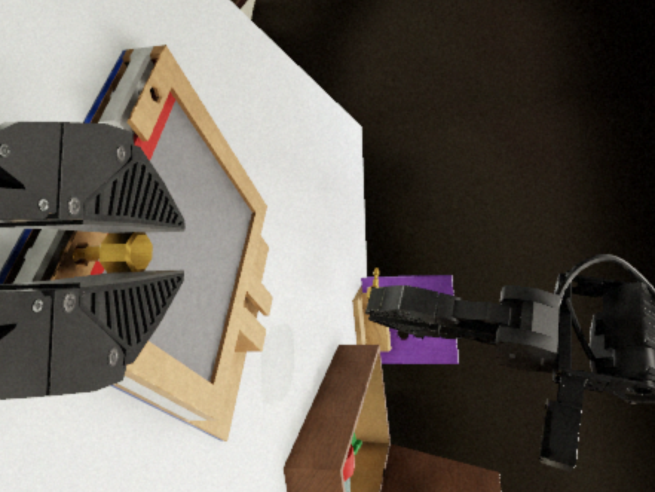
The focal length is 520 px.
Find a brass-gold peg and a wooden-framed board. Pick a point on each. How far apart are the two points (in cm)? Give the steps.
Brass-gold peg: at (128, 244), depth ≈ 18.7 cm
Wooden-framed board: at (162, 384), depth ≈ 24.2 cm
Offset in the image plane ≈ 7.3 cm
Depth offset = 24.2 - 18.7 = 5.5 cm
Distance = sqrt(offset in the image plane^2 + depth offset^2) = sqrt(7.3^2 + 5.5^2) = 9.1 cm
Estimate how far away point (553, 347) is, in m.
0.458
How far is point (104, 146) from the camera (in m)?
0.146
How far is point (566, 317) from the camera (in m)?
0.493
